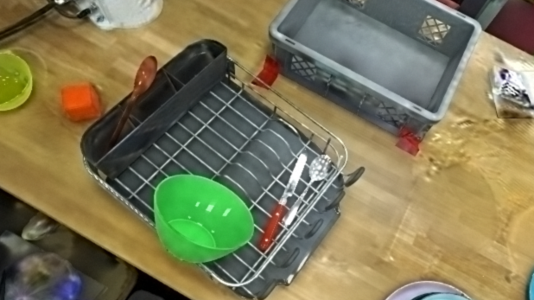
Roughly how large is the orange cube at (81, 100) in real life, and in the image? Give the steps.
Actual size ≈ 6.7 cm
Edges: (62, 104), (98, 98)
Size in the image = sqrt((98 - 62)^2 + (104 - 98)^2) = 36 px
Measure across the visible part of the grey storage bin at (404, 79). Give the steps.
Actual size ≈ 39.2 cm
Edges: (286, 3), (456, 88)
Size in the image = sqrt((456 - 286)^2 + (88 - 3)^2) = 190 px
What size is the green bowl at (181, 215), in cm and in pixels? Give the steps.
Actual size ≈ 15.5 cm
Edges: (154, 218), (253, 218)
Size in the image = 253 - 154 = 99 px
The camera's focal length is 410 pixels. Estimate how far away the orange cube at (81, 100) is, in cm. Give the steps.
Depth = focal length * actual size / size in the image = 410 * 6.7 / 36 = 76.3 cm
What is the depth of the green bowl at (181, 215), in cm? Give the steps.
Depth = focal length * actual size / size in the image = 410 * 15.5 / 99 = 64.2 cm
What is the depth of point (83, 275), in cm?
87.0
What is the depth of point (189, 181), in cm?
66.1
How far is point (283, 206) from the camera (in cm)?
73.6
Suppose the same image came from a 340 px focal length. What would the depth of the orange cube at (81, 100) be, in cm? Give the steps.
Depth = focal length * actual size / size in the image = 340 * 6.7 / 36 = 63.3 cm
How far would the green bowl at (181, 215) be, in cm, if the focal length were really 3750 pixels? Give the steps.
Depth = focal length * actual size / size in the image = 3750 * 15.5 / 99 = 587.1 cm
